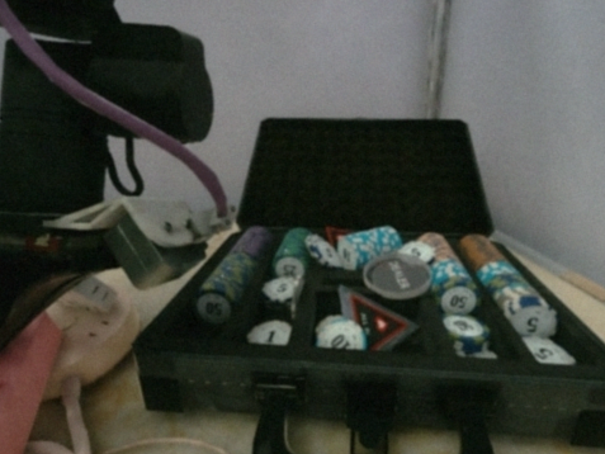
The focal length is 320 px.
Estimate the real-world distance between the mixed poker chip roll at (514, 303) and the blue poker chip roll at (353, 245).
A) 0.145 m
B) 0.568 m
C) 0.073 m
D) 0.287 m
A)
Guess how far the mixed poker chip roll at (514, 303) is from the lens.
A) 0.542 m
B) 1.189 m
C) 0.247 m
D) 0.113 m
C)
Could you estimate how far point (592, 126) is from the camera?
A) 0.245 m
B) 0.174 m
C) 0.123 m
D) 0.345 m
D)
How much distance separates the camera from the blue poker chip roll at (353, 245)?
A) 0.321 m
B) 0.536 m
A)
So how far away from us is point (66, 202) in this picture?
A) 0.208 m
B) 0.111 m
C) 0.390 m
A)
